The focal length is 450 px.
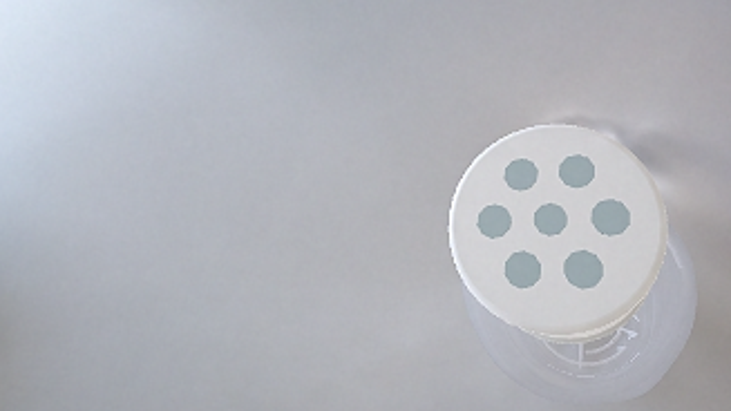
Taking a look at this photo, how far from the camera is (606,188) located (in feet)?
0.184

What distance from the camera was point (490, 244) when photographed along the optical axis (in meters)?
0.062

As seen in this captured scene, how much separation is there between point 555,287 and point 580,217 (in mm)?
10

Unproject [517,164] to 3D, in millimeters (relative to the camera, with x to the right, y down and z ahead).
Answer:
(24, -6, 63)

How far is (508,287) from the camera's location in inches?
2.34

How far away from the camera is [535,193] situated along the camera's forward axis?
0.061 metres

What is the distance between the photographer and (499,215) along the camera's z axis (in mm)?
63

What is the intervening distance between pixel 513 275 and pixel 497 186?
0.013 meters

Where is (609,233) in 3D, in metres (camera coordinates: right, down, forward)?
(0.034, 0.004, 0.055)

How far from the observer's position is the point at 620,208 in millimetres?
55

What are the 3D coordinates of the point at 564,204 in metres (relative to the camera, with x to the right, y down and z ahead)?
(0.029, 0.000, 0.058)

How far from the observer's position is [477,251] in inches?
2.47

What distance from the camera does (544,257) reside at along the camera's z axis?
2.29 inches

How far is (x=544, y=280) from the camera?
5.7 cm
